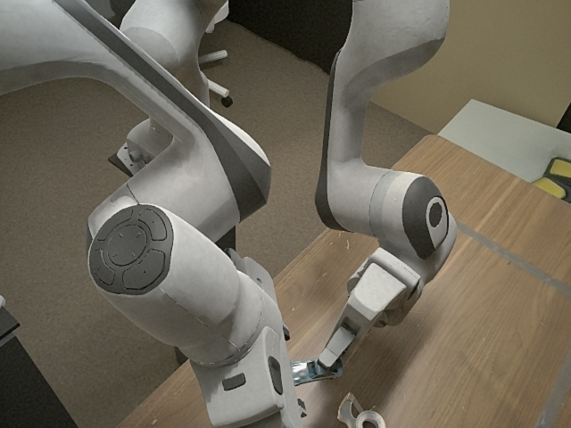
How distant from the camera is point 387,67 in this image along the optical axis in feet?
1.958

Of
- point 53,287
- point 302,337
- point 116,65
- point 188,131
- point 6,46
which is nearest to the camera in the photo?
point 6,46

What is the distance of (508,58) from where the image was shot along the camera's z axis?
2.131 metres

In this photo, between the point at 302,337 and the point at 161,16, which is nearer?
the point at 161,16

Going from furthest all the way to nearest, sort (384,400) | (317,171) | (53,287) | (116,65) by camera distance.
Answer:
(317,171)
(53,287)
(384,400)
(116,65)

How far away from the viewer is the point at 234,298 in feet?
1.343

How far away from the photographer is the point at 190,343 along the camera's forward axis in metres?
0.404

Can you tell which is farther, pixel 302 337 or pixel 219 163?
pixel 302 337

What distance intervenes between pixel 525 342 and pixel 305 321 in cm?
36.4

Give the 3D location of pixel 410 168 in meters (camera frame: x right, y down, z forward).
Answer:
(0.270, -0.097, 1.114)

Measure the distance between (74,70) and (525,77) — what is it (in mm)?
2145

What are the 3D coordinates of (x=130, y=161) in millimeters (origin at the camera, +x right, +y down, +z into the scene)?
(-317, -107, 1060)

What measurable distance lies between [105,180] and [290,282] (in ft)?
5.132

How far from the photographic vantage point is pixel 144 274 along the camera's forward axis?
355 mm

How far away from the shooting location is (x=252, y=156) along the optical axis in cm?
45.4

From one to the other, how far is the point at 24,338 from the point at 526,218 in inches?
62.11

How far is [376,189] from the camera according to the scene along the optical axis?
66.5cm

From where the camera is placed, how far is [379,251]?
24.99 inches

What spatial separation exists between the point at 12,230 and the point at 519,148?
202.5cm

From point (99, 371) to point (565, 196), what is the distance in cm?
171.4

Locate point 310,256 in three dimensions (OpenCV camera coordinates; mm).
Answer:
(46, 77, 943)

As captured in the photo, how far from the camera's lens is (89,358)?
1699mm

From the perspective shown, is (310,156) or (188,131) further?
(310,156)
